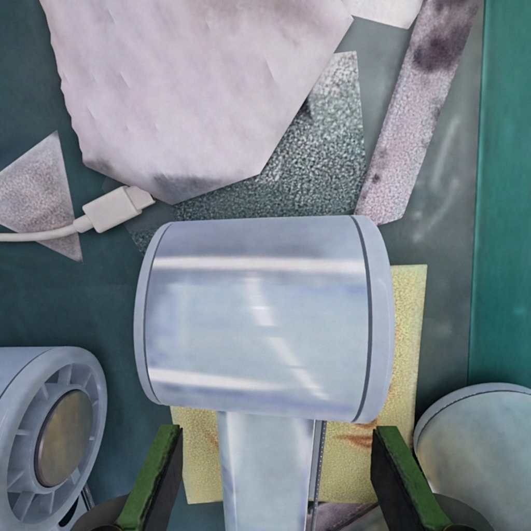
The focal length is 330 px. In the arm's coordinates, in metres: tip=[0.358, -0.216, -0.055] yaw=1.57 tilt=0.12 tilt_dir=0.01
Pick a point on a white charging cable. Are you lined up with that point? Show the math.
White charging cable: at (7, 236)
Spot straight below the gripper: (275, 415)
Gap right in the image ≈ -0.099 m
Gap up in the image ≈ 0.075 m
Image right, in the arm's axes = (cos(yaw), sin(yaw)) = (cos(1.57), sin(1.57)) = (0.001, 1.000)
Image up, in the arm's axes = (-sin(yaw), cos(yaw)) = (-1.000, 0.001)
Move = gap right · image right + gap up · image up = -0.099 · (0.001, 1.000) + 0.075 · (-1.000, 0.001) = (-0.075, -0.099) m
Goal = tip + move = (0.358, -0.216) + (-0.075, -0.099) = (0.283, -0.315) m
Length of the move = √((-0.075)² + (-0.099)²) = 0.124 m
Lined up (within 0.02 m)? 0.124 ≥ 0.02, so no
